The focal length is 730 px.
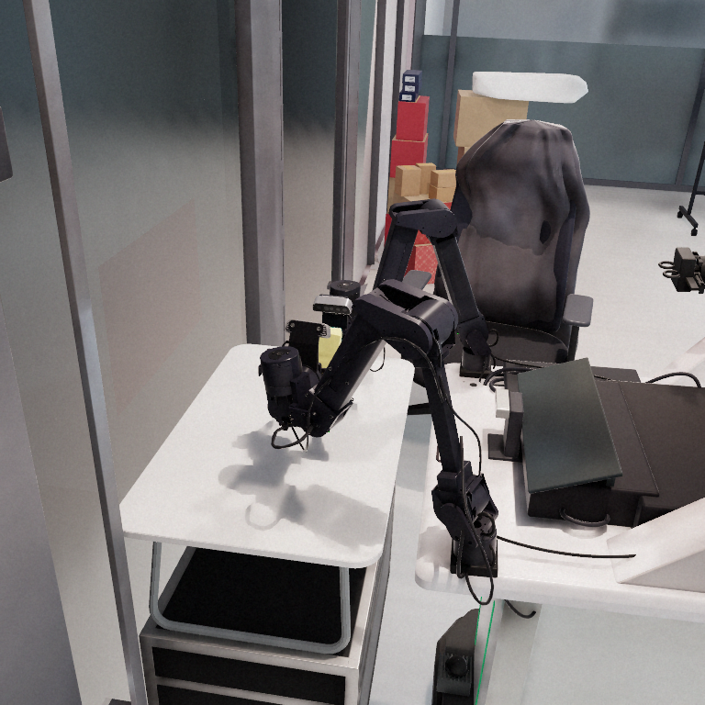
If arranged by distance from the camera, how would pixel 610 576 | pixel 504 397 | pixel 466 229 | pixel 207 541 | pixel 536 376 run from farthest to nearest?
pixel 466 229 > pixel 536 376 > pixel 504 397 > pixel 207 541 > pixel 610 576

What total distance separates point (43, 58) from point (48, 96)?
3.9 centimetres

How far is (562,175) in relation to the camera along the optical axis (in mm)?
2354

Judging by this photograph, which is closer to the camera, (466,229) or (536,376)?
(536,376)

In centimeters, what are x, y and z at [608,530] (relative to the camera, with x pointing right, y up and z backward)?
(39.7, -27.6, -113.2)

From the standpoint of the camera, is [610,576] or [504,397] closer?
[610,576]

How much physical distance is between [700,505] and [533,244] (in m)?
1.543

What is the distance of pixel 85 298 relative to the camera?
0.921 metres

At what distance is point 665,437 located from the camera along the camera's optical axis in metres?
1.254

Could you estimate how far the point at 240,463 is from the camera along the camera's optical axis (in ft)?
4.436

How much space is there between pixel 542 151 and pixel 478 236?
1.155 ft

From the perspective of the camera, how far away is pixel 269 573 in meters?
1.462

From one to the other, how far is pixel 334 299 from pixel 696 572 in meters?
0.751

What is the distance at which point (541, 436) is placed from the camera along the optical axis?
1.210 meters

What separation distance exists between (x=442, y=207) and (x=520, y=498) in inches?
22.56

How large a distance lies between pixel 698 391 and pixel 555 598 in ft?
1.942

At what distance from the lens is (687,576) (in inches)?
39.56

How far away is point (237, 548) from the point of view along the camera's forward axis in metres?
1.152

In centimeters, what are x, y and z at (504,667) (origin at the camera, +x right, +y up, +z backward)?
(27.8, -57.8, -133.6)

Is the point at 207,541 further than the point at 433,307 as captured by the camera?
Yes

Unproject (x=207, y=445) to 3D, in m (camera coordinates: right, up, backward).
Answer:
(-0.278, -0.179, -1.400)

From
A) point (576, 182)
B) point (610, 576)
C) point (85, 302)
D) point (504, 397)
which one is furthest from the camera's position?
point (576, 182)

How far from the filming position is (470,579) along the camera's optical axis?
3.439 ft
